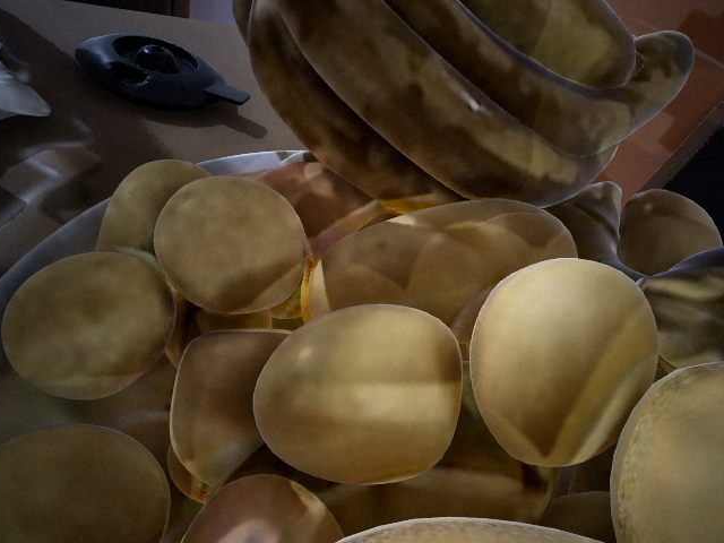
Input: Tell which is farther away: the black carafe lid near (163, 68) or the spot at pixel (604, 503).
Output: The black carafe lid near (163, 68)
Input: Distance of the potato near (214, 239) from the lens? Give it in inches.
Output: 5 inches
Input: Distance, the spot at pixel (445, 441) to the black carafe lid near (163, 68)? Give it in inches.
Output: 12 inches
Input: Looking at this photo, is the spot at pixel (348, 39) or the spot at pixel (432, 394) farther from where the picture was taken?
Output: The spot at pixel (348, 39)
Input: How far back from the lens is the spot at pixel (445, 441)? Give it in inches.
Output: 3 inches
